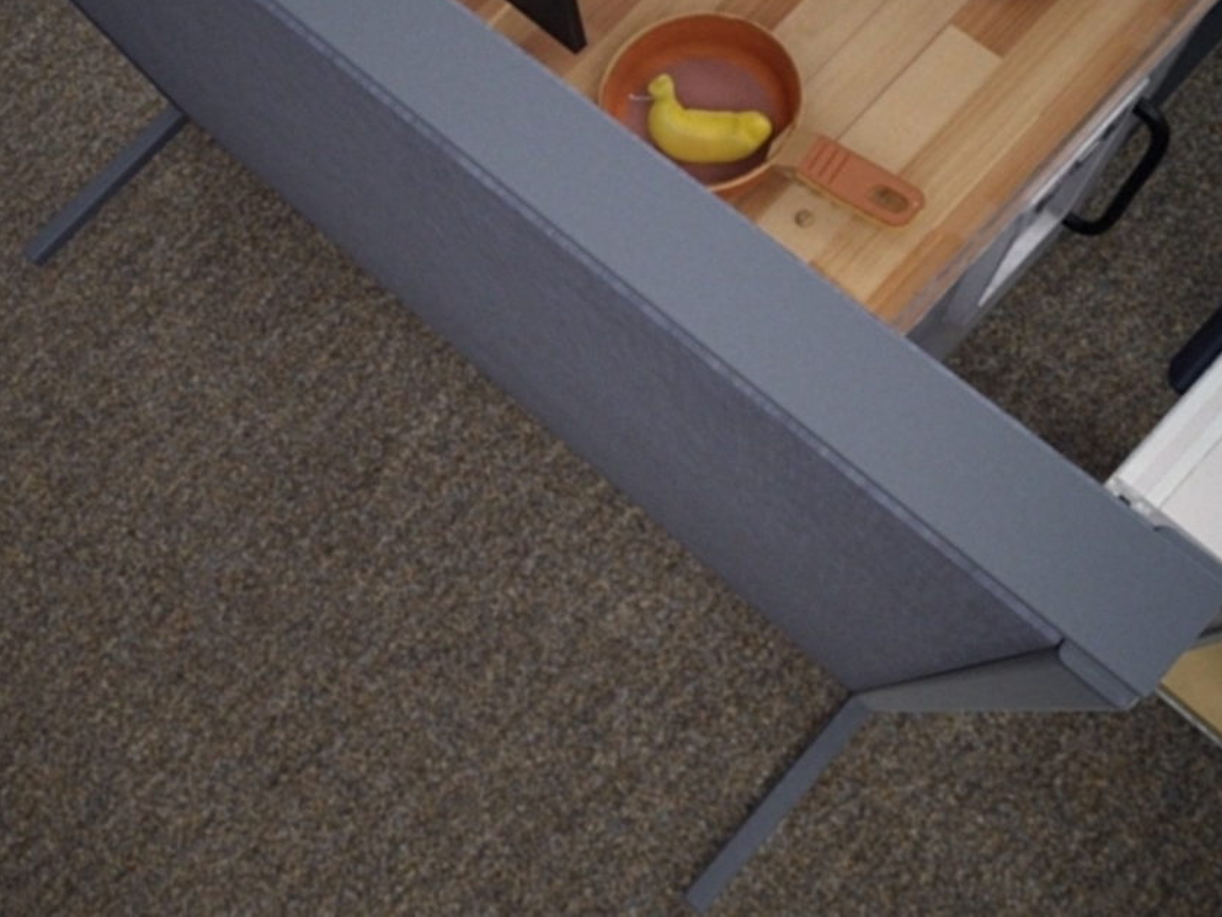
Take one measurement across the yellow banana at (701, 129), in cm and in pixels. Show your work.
Real size ≈ 5.0 cm
Opposite edges: (651, 109), (754, 150)
Apparent size = √((754 − 651)² + (150 − 109)²) = 111 px
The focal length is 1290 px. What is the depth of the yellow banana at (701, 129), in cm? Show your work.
Depth = focal length × real size ÷ apparent size = 1290 × 5.0 ÷ 111 = 58.1 cm
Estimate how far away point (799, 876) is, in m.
0.983
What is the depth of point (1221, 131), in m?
1.116
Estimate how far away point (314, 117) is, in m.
0.496
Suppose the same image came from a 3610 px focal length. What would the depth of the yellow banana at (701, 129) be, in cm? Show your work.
Depth = focal length × real size ÷ apparent size = 3610 × 5.0 ÷ 111 = 162.6 cm
